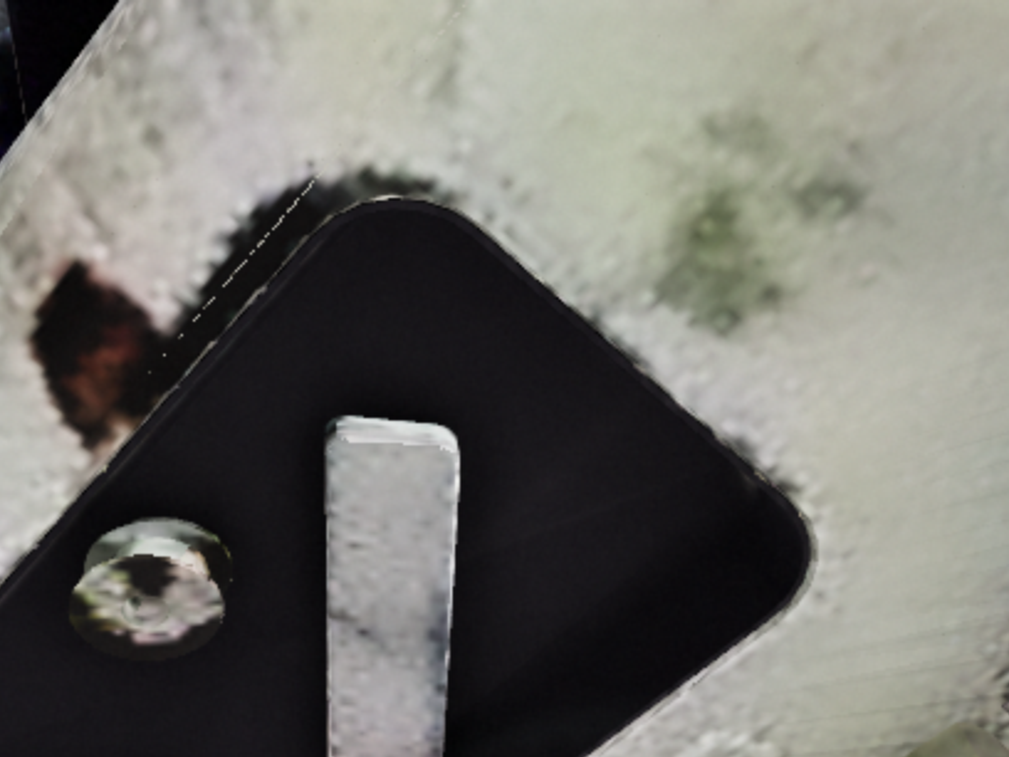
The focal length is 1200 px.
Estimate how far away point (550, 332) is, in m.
0.14
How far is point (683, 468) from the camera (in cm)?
14.5
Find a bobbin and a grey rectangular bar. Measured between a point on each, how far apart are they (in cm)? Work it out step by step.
Bobbin: at (144, 597), depth ≈ 15.0 cm
Grey rectangular bar: at (401, 570), depth ≈ 14.5 cm
Gap across the image ≈ 3.2 cm
Depth gap = 15.0 − 14.5 = 0.5 cm
Total distance = √(gap across the image² + depth gap²) = √(3.2² + 0.5²) = 3.2 cm
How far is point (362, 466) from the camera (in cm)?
13.7
